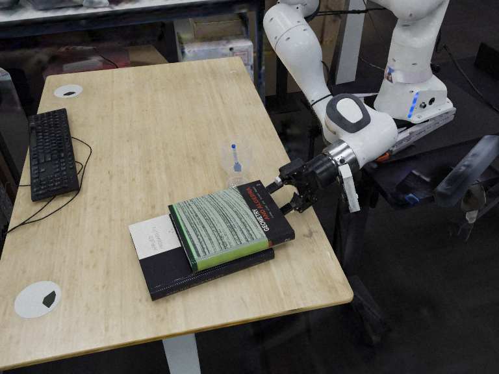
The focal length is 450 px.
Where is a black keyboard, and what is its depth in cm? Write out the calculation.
Location: (53, 156)
Opposite edges: (29, 158), (73, 151)
Size in pixels = sqrt((73 - 29)**2 + (158 - 151)**2) = 45 px
Real size ~ 12.4 cm
Distance = focal length * real size / size in pixels = 450 * 12.4 / 45 = 124.0 cm
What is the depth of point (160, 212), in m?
1.15
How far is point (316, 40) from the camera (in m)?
1.15
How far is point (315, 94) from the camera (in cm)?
121.6
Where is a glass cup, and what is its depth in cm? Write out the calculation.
Location: (240, 163)
Opposite edges: (220, 161), (253, 161)
Size in pixels = 253 - 220 = 33 px
Real size ~ 8.3 cm
Distance = focal length * real size / size in pixels = 450 * 8.3 / 33 = 113.2 cm
